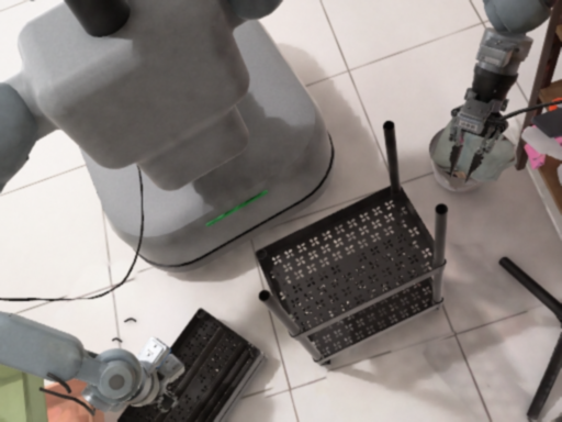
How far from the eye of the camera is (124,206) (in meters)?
1.36

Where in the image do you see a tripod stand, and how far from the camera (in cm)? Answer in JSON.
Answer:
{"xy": [557, 357], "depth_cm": 120.6}

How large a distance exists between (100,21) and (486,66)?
0.58 metres

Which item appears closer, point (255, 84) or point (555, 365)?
point (555, 365)

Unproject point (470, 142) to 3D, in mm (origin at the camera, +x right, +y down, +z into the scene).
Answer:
(426, -154, 1322)

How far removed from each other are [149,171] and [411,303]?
674 mm

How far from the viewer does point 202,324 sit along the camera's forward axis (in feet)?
4.83

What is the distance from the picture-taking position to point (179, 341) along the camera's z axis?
55.67 inches

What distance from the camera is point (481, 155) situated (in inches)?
39.01

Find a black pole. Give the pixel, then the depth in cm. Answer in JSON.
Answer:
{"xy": [278, 314], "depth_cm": 95.8}

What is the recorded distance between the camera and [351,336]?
53.23 inches

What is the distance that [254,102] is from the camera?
4.557ft

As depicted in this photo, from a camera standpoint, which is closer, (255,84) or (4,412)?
(4,412)

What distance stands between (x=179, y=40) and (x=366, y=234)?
0.55 metres

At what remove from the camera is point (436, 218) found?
0.90 meters

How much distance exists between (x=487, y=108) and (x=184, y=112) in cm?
47.7

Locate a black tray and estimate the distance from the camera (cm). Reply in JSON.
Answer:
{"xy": [238, 398], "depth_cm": 137.1}

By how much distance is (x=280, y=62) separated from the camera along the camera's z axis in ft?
4.74

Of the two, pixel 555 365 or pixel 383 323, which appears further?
pixel 383 323

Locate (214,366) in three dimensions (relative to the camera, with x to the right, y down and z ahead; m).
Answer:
(-0.157, 0.368, 1.391)
